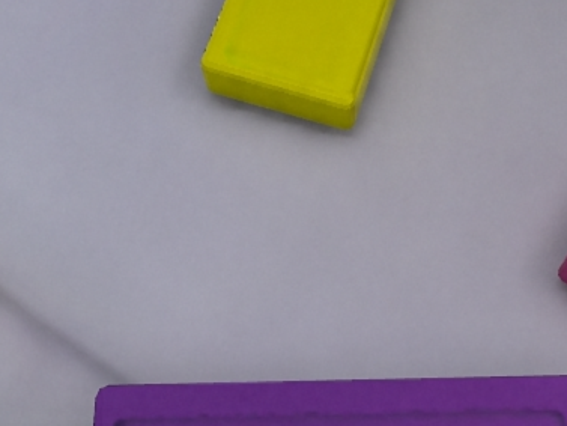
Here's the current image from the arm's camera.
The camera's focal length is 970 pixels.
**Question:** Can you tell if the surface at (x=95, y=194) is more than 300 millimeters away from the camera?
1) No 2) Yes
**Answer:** 1

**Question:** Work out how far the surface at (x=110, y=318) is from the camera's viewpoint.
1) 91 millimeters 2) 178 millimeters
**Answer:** 2

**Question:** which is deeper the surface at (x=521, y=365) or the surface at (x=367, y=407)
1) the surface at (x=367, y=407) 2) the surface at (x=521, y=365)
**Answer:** 2

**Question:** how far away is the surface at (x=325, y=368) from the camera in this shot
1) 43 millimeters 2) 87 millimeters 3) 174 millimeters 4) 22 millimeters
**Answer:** 3

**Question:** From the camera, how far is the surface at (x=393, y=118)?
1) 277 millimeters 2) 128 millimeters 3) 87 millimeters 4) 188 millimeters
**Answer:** 4

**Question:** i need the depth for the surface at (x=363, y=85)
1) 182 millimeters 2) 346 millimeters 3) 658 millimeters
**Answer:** 1

